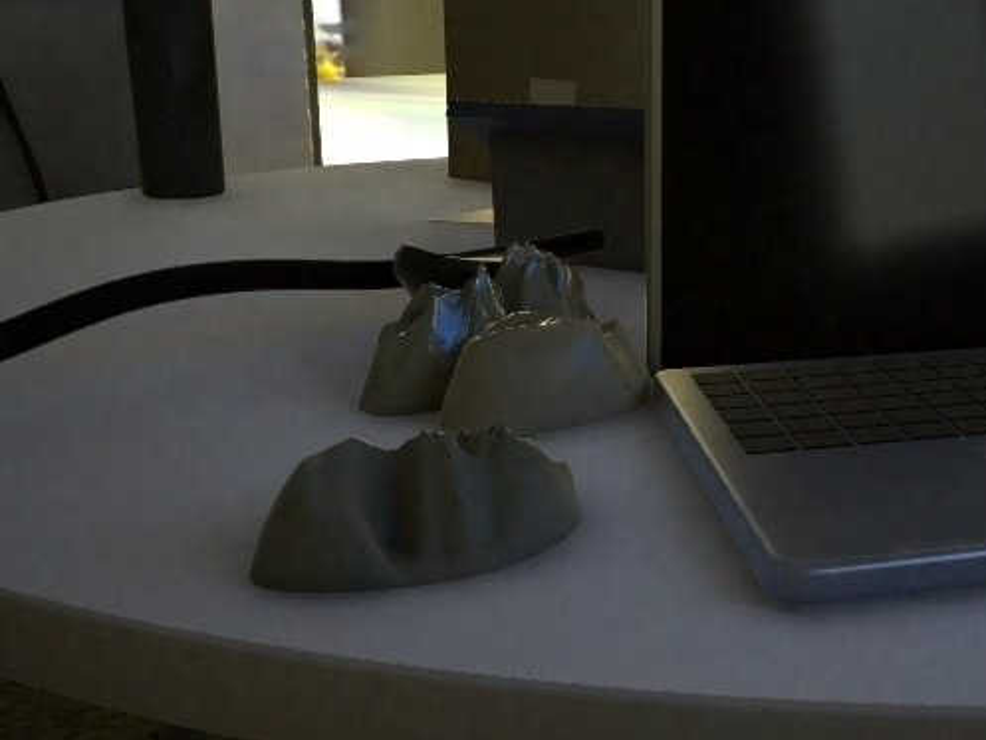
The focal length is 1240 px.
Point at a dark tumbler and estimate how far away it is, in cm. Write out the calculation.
Pixel: (187, 120)
Opposite edges: (129, 80), (218, 73)
Size in the image = sqrt((218 - 129)**2 + (80 - 73)**2) = 89 px
True size ~ 7.9 cm
Distance from the camera = focal length * true size / size in the image = 1240 * 7.9 / 89 = 110.1 cm
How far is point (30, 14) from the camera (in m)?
1.39
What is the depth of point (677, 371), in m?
0.54
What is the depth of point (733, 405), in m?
0.49
